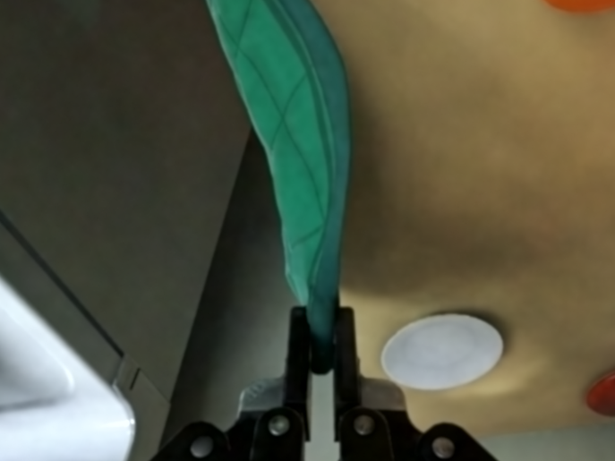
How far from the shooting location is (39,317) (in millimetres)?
334

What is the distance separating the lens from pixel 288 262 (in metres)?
0.220

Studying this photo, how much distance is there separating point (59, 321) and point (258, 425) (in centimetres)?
31.3

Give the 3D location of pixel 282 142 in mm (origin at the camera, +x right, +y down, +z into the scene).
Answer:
(-9, -31, 161)

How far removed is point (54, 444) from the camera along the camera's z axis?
41.3 cm

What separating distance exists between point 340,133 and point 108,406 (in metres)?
0.389

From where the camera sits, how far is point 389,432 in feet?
0.344

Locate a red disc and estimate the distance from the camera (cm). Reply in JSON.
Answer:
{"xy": [613, 388], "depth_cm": 36.2}

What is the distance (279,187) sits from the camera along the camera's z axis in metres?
0.163

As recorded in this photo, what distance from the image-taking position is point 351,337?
0.417 ft

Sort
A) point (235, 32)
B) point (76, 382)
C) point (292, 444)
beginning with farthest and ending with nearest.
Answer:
point (76, 382) > point (235, 32) > point (292, 444)

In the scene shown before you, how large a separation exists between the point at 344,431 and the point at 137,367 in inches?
15.19

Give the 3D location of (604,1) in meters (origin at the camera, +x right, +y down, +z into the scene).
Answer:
(0.131, -0.100, 0.199)

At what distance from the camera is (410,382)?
0.357m

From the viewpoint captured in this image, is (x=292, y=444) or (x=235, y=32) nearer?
(x=292, y=444)

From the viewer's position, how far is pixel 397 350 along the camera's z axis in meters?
0.342

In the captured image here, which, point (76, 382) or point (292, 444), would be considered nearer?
point (292, 444)

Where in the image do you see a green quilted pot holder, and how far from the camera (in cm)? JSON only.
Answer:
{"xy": [308, 181], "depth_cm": 14.8}

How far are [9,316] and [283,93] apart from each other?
0.311m

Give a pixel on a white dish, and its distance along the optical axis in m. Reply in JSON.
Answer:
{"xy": [474, 345], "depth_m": 0.340}
